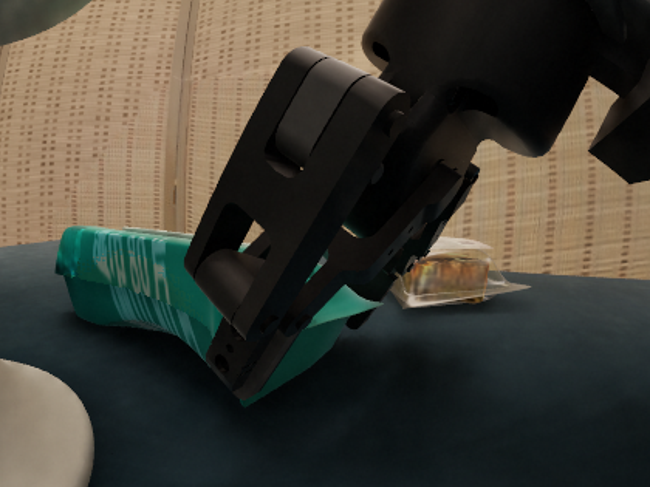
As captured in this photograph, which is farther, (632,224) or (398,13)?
(632,224)

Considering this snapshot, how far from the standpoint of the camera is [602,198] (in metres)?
0.412

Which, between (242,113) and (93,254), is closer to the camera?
(93,254)

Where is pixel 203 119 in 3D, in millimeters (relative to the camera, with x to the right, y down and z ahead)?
(-262, -267, 692)

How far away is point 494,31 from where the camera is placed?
67mm

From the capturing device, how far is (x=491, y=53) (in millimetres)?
69

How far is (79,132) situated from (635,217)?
1.065m

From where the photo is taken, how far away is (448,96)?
0.254 ft

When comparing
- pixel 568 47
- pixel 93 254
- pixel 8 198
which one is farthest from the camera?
pixel 8 198

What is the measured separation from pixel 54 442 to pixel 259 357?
0.231ft

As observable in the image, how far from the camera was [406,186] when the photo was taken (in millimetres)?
90

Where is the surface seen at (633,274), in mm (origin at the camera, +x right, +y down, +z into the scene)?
(476, 52, 390)

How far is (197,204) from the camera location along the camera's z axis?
71.9 cm

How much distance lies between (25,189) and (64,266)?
2.197 ft

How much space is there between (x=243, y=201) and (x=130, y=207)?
2.475 ft

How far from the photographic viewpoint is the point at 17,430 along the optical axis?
6.0cm

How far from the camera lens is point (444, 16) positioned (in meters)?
0.071

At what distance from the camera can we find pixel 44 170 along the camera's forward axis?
1.946ft

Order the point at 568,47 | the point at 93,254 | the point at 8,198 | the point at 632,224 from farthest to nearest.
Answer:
the point at 8,198 → the point at 632,224 → the point at 93,254 → the point at 568,47

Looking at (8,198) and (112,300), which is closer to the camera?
(112,300)

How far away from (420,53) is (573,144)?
0.513 meters

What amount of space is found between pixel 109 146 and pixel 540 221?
33.61 inches

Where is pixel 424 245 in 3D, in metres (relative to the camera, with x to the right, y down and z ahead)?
(0.042, 0.001, 0.145)
